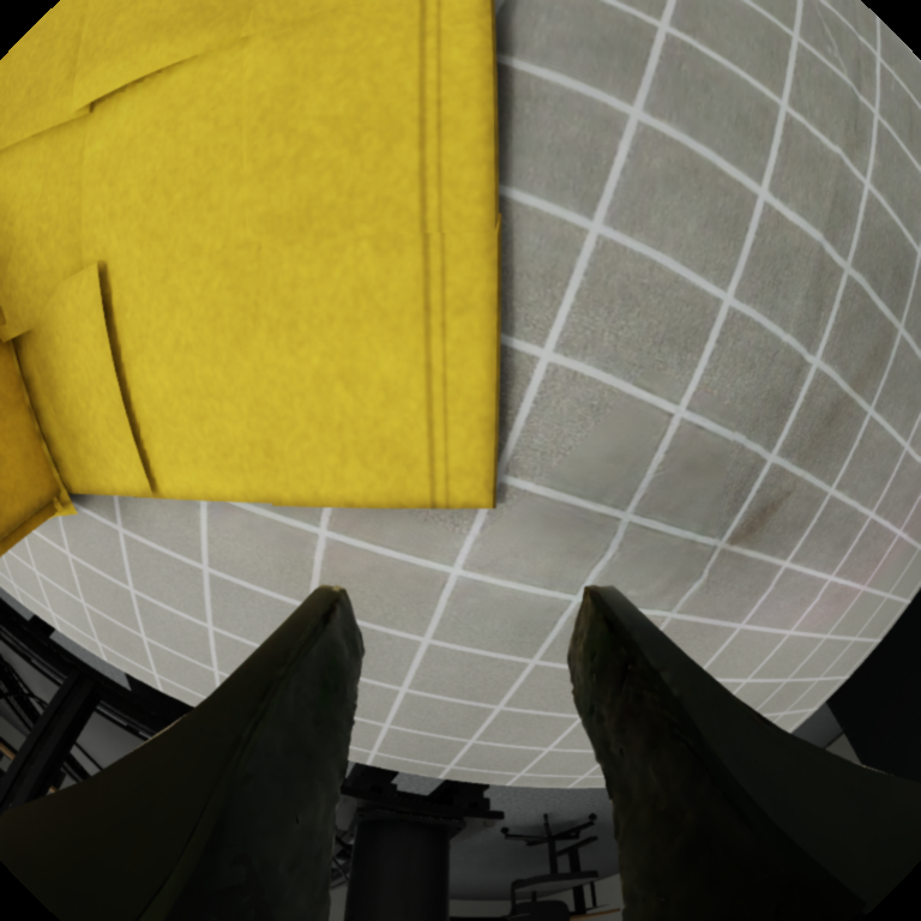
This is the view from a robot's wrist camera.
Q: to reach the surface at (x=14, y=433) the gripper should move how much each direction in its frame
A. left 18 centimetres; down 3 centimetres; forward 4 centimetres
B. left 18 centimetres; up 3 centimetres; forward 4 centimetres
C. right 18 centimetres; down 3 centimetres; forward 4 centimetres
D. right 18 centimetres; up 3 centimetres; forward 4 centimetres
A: B
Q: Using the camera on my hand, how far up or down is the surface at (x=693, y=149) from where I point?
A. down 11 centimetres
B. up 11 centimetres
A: B
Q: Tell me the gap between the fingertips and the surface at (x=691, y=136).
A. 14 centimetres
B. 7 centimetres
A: A
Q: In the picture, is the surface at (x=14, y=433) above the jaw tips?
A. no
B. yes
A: B
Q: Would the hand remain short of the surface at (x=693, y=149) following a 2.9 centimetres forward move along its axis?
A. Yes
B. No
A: A
